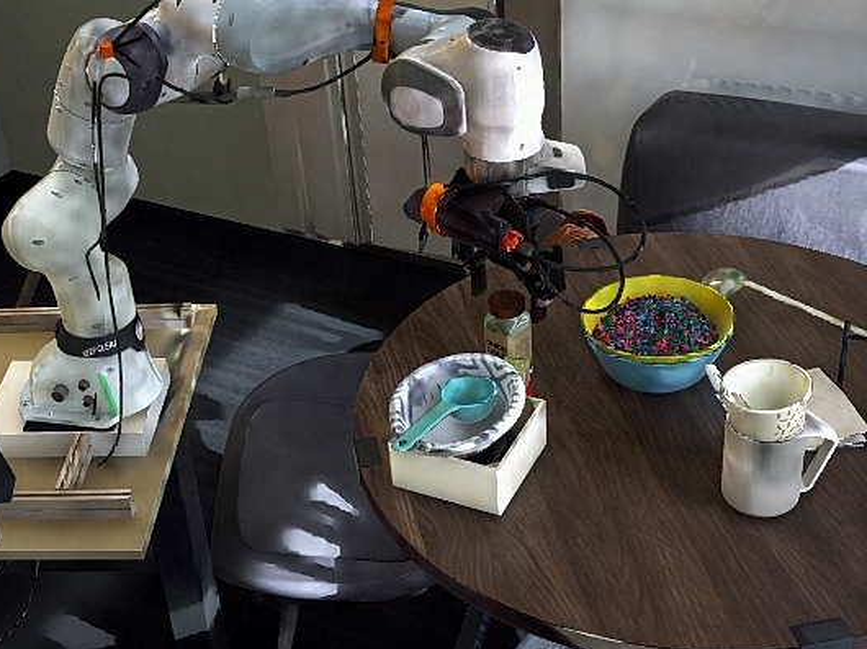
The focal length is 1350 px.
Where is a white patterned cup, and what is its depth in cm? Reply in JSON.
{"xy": [779, 381], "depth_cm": 138.3}
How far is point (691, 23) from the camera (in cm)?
303.8
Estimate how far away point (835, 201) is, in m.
2.679
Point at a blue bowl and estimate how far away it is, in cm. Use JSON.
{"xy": [679, 380], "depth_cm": 155.5}
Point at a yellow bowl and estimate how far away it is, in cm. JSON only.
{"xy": [691, 288], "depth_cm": 164.2}
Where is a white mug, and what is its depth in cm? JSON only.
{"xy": [750, 489], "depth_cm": 137.8}
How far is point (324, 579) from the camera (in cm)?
226.7
